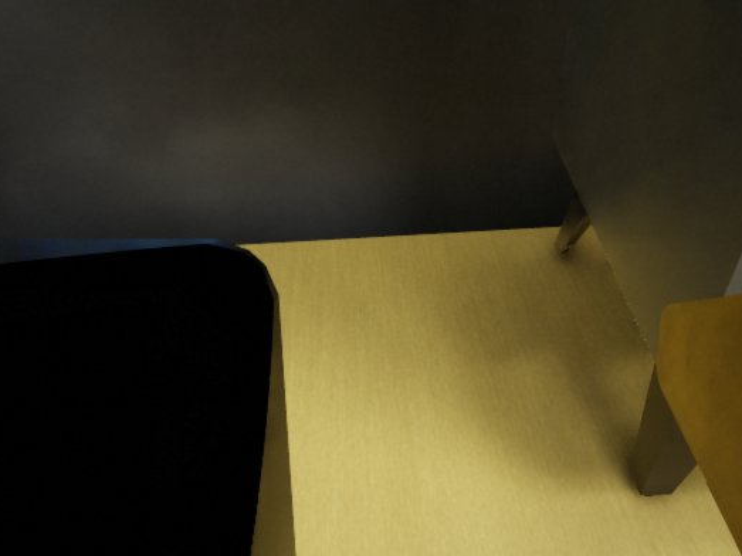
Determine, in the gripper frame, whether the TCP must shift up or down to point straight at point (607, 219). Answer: You'd move down.
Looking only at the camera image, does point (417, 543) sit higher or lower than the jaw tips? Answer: In the camera image, point (417, 543) appears lower than the jaw tips.
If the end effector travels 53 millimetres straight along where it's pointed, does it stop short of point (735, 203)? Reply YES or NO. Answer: YES
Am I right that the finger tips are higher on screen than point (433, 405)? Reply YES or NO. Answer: YES.
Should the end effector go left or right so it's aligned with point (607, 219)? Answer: It's right for point (607, 219).
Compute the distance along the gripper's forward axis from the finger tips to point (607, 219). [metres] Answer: About 0.269 metres.
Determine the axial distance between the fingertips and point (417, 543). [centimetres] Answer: I'd say 19.4 centimetres.
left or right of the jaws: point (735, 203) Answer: That's right.
